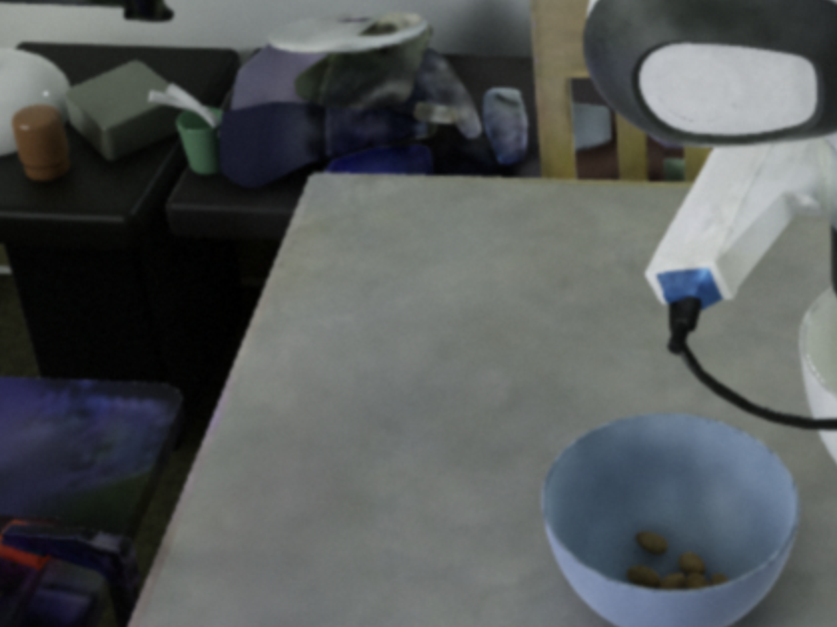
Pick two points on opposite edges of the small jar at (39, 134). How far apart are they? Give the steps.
Actual size ≈ 9.5 cm
Edge pixels: (32, 103), (49, 179)
Size in the image = √((49 − 32)² + (179 − 103)²) = 78 px
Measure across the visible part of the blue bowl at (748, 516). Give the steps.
Actual size ≈ 14.7 cm
Edge pixels: (545, 526), (797, 526)
Size in the image = 797 − 545 = 252 px
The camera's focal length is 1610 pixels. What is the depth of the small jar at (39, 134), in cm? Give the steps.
Distance from the camera = focal length × actual size ÷ size in the image = 1610 × 9.5 ÷ 78 = 196.1 cm
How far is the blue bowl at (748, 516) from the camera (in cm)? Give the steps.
Distance from the camera = focal length × actual size ÷ size in the image = 1610 × 14.7 ÷ 252 = 93.9 cm
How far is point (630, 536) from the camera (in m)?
1.000
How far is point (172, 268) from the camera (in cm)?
214.6
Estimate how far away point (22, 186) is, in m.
1.969
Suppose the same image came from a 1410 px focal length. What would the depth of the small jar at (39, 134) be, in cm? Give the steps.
Distance from the camera = focal length × actual size ÷ size in the image = 1410 × 9.5 ÷ 78 = 171.7 cm
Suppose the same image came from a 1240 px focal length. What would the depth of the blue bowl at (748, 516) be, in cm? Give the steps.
Distance from the camera = focal length × actual size ÷ size in the image = 1240 × 14.7 ÷ 252 = 72.3 cm
